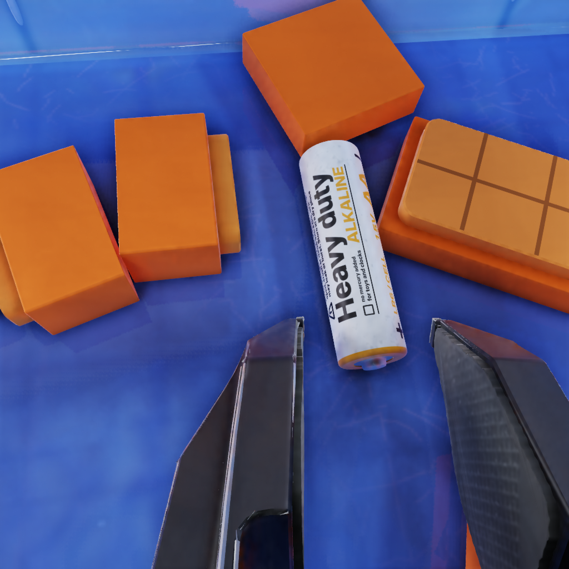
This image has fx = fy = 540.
> If I'm looking through this camera, how far away is the square orange brick @ (x=348, y=65)?
about 5.0 in
> From this vantage point, how far off is the point at (x=434, y=548)?
about 4.1 in
> how far away is the battery @ (x=372, y=295) from the camera in this shot
about 4.2 in
> Guess how far the point at (x=215, y=308) is from the lens.
about 4.7 in
> Estimate the true distance between the square orange brick @ (x=348, y=65) and the battery @ (x=372, y=295).
about 2.2 in
> Using depth, how far is the point at (x=434, y=548) from the point at (x=455, y=432)?
about 1.2 in
